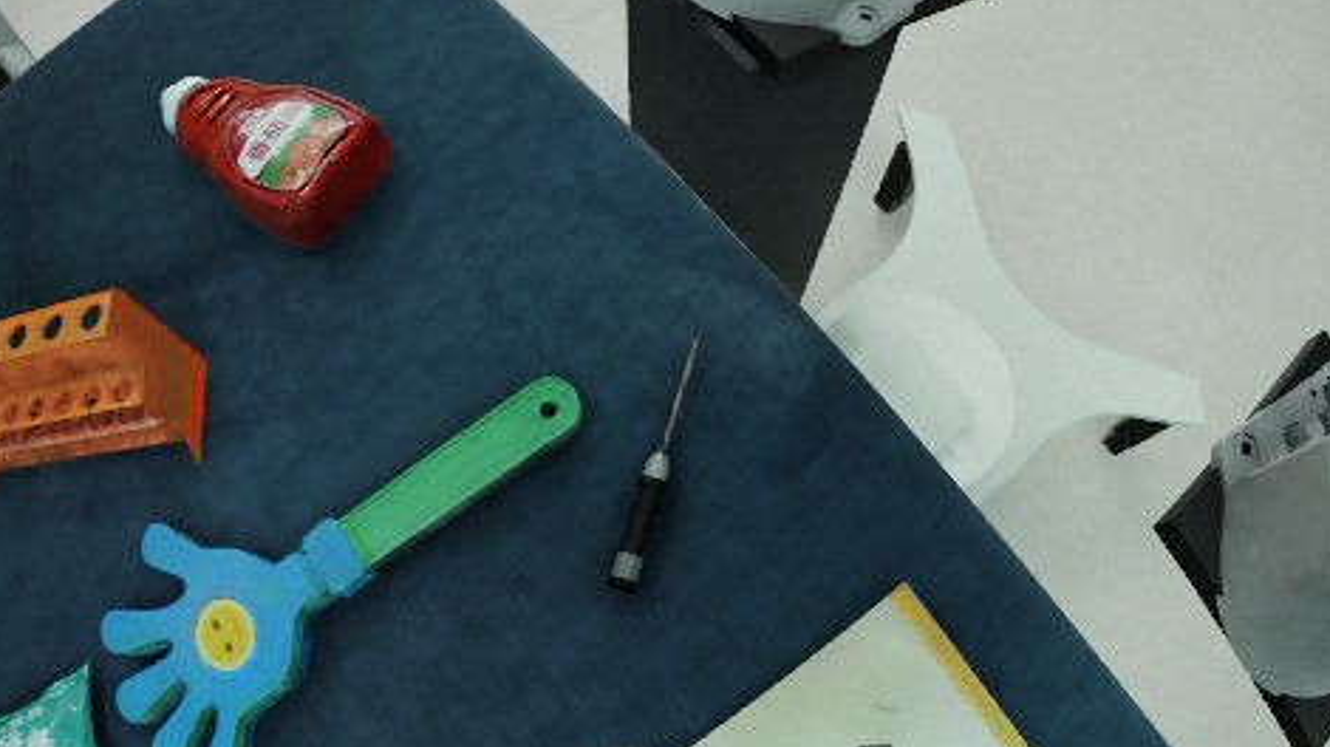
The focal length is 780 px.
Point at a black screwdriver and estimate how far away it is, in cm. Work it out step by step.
Location: (649, 499)
Endpoints: (620, 593), (697, 333)
Span in pixels = √((697 − 620)² + (593 − 333)²) = 271 px
True span ≈ 12.6 cm
Distance = focal length × true span / span in pixels = 780 × 12.6 / 271 = 36.3 cm
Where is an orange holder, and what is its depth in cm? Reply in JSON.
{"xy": [111, 360], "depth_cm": 28.4}
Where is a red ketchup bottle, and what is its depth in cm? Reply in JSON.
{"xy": [332, 151], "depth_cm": 34.1}
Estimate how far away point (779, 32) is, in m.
0.423
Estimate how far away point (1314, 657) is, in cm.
28.4
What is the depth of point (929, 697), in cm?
31.8
